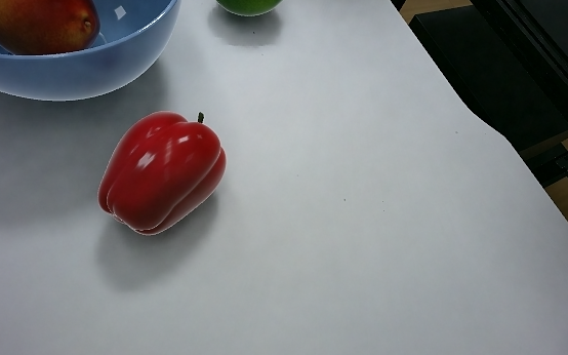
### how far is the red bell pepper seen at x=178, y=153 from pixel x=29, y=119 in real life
about 15.9 cm

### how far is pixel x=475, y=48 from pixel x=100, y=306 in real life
about 91.8 cm

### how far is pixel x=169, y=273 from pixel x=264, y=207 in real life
about 9.2 cm

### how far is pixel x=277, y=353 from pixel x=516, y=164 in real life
about 34.0 cm

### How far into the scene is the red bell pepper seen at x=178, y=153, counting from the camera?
about 24.0 cm

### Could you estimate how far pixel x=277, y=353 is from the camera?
about 27.3 cm

